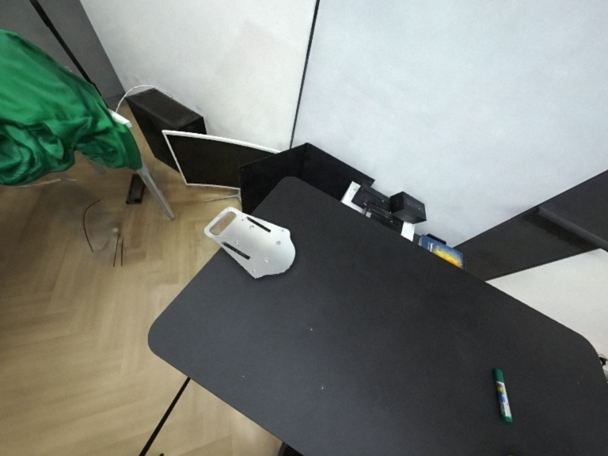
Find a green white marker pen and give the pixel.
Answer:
(505, 404)

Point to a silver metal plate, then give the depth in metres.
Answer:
(264, 251), 0.608 metres

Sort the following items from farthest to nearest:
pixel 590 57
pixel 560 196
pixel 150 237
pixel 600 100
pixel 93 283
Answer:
pixel 150 237 > pixel 93 283 > pixel 560 196 > pixel 600 100 > pixel 590 57

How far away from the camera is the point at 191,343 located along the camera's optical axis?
18.58 inches

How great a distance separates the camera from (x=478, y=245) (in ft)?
3.637

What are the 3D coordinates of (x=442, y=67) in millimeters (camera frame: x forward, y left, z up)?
(707, -492, 571)

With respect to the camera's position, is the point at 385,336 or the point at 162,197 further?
the point at 162,197

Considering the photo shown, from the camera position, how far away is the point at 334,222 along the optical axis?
749 millimetres

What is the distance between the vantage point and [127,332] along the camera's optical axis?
103.6 centimetres

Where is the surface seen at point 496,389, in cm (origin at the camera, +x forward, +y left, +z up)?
(56.6, -55.0, -46.2)

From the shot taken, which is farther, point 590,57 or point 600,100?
point 600,100

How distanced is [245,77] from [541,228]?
1657 millimetres

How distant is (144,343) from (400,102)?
5.528 ft

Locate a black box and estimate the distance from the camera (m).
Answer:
(366,196), 1.042 m

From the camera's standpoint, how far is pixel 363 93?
0.882m

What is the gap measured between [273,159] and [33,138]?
2.697ft

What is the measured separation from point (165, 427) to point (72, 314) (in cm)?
74.1

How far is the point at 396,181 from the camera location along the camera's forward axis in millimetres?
1093

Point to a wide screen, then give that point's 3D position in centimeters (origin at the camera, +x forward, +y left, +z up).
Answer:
(201, 153), at (125.5, 64.9, 47.3)

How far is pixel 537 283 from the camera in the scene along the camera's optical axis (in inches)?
42.99

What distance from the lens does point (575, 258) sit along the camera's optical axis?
913mm
